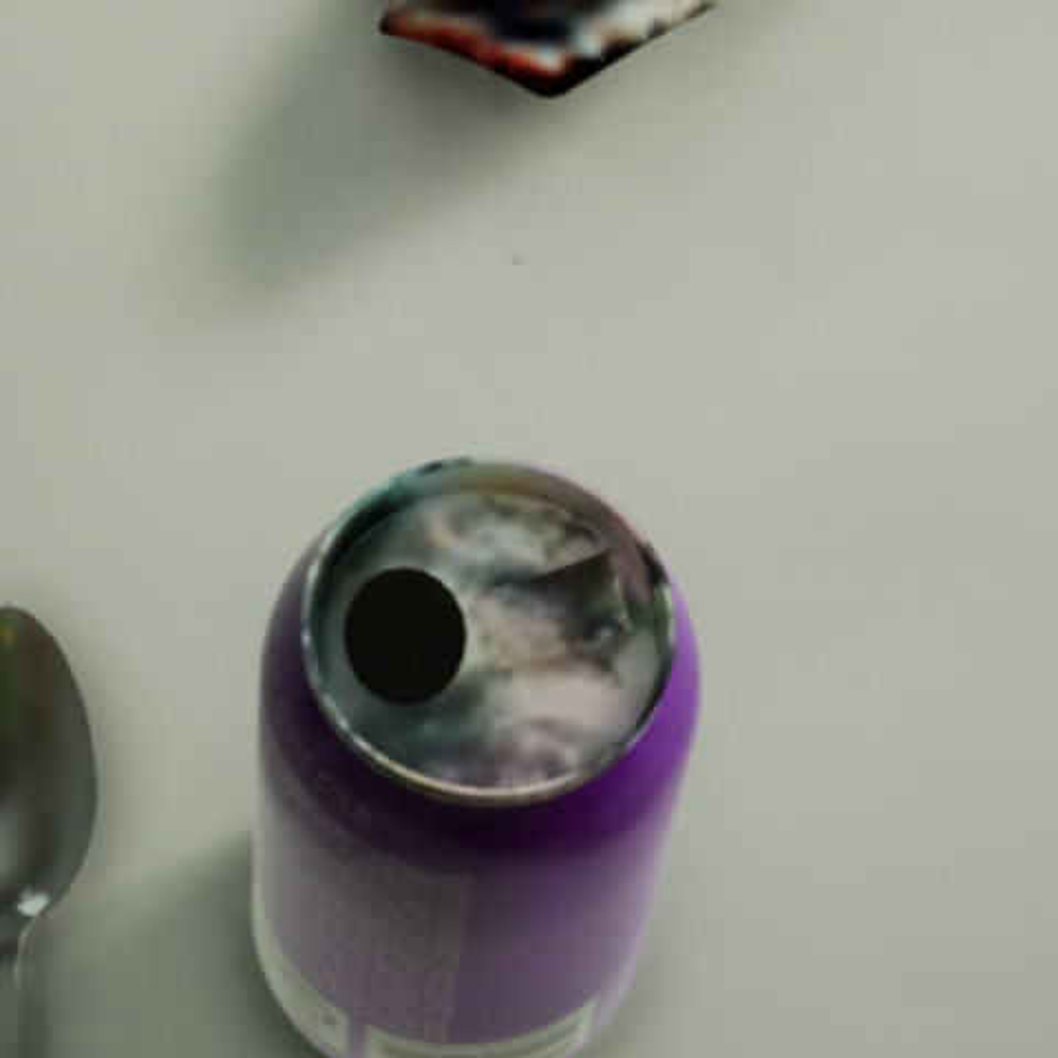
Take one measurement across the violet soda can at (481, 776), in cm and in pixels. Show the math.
Real size ≈ 6.5 cm
Edges: (256, 769), (681, 783)
Size in pixels = sqrt((681 - 256)^2 + (783 - 769)^2) = 425 px
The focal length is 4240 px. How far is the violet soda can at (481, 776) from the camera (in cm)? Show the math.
Distance = focal length * real size / size in pixels = 4240 * 6.5 / 425 = 64.8 cm
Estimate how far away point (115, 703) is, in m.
0.739
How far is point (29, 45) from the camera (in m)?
0.804
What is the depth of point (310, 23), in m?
0.810
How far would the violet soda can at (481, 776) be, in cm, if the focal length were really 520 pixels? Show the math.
Distance = focal length * real size / size in pixels = 520 * 6.5 / 425 = 8.0 cm
